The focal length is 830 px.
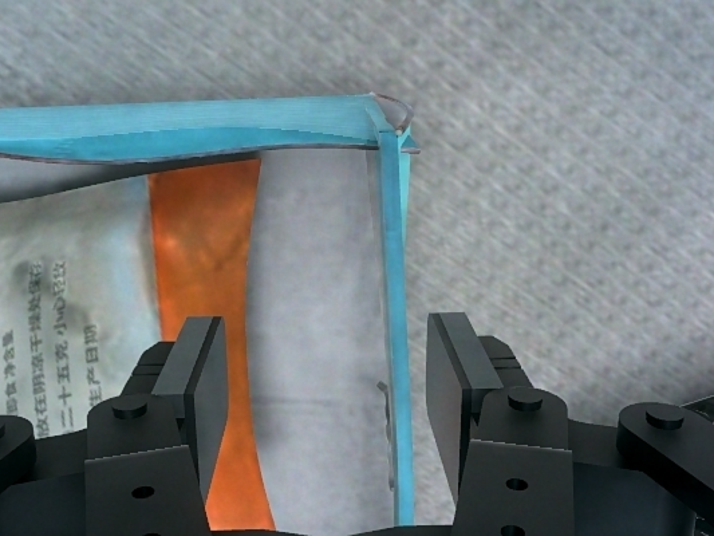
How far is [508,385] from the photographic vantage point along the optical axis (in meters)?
0.14

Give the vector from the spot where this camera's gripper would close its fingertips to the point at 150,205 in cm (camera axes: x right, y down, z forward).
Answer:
(-5.6, -3.9, 8.8)

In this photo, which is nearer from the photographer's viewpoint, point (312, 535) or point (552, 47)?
point (552, 47)

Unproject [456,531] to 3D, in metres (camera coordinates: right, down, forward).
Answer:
(0.010, 0.026, 0.084)

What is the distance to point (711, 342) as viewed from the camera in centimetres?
30.0

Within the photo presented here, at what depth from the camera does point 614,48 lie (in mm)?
268

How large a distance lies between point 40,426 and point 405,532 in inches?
6.92

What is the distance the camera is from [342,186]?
270 mm

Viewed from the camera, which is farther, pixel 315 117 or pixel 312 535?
pixel 312 535

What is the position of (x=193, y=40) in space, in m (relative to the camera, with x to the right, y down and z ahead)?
(-0.051, -0.071, 0.260)

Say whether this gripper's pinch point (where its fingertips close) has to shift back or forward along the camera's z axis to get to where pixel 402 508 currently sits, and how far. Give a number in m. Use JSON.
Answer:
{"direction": "forward", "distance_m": 0.033}

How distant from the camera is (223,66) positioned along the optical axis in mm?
263

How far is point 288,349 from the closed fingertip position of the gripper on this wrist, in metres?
0.13

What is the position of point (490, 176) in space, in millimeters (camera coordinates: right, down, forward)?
(44, -30, 278)

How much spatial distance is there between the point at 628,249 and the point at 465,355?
0.546 ft

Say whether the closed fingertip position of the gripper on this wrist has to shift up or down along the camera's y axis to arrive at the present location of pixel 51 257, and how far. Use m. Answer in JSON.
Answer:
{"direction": "up", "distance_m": 0.023}

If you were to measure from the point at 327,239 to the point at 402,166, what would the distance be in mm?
102

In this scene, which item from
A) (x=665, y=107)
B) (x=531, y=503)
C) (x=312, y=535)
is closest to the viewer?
(x=531, y=503)

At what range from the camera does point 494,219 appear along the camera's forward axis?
0.926 feet

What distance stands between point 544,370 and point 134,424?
20.9cm

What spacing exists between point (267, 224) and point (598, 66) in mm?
118

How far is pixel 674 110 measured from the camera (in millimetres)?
274

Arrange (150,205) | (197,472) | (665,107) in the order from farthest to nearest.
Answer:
(665,107) → (150,205) → (197,472)

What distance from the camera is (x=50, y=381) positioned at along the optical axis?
238 mm

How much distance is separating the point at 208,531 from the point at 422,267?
207 mm

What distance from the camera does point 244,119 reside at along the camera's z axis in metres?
0.19
